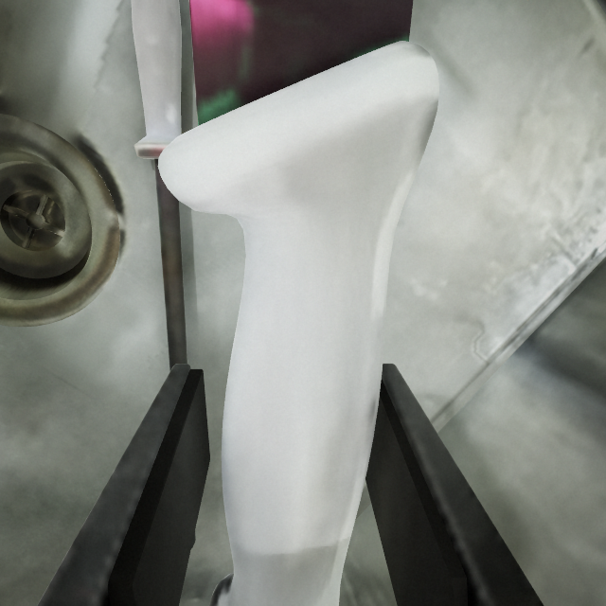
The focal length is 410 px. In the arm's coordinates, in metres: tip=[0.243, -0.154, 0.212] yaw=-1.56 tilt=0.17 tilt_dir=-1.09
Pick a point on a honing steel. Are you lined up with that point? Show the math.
Honing steel: pixel (158, 50)
Going straight down, the gripper lands at: (240, 269)
Offset right in the picture ~ -0.039 m
Offset up in the picture ~ 0.114 m
Picture right, in the arm's axes = (cos(yaw), sin(yaw)) = (cos(-1.56), sin(-1.56)) = (0.011, -1.000)
Picture up, in the arm's axes = (-sin(yaw), cos(yaw)) = (1.000, 0.011)
Move = offset right * picture right + offset up * picture up = -0.039 * (0.011, -1.000) + 0.114 * (1.000, 0.011) = (0.114, 0.040) m
Goal = tip + move = (0.243, -0.154) + (0.114, 0.040) = (0.357, -0.114) m
Length of the move = sqrt(0.114**2 + 0.040**2) = 0.121 m
Lined up (within 0.02 m)? 0.121 >= 0.02, so no
